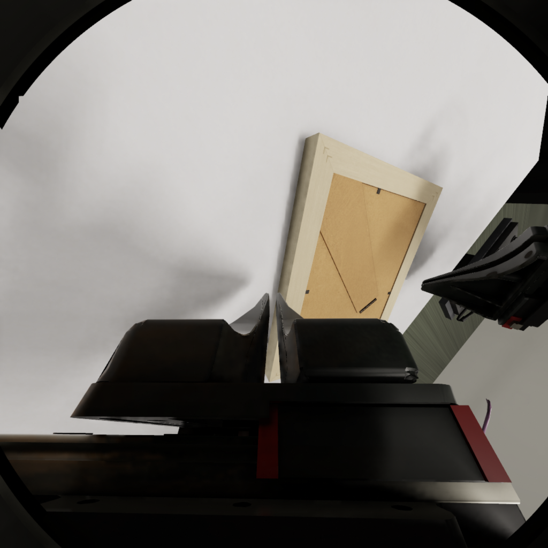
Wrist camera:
Q1. Can you tell if the spot at pixel [47, 373] is more than 0.33 m away from the camera?
A1. Nope.

Q2. What's the distance to the spot at pixel [472, 279] from the camera position in metres?
A2. 0.224 m.

Q3. Measure the straight-line distance from the spot at pixel [363, 20] to the spot at pixel [495, 103]. Answer in metres.
A3. 0.246 m.

Q4. How far from the camera would you say the spot at pixel [171, 259] is in metres?
A4. 0.139 m.

Q5. What is the distance between the camera and the spot at pixel [328, 121] in metres?
A5. 0.153 m.

Q6. Compute the depth of the spot at pixel [363, 20] in camera coordinates. Answer in metres.
A6. 0.138 m.

Q7. Who's closer to the camera, the spot at pixel [197, 107] or the spot at pixel [495, 103]?
A7. The spot at pixel [197, 107].

Q8. What is the Euclidean distance between the spot at pixel [328, 121] and the spot at pixel [472, 279] in metres?
A8. 0.247 m.

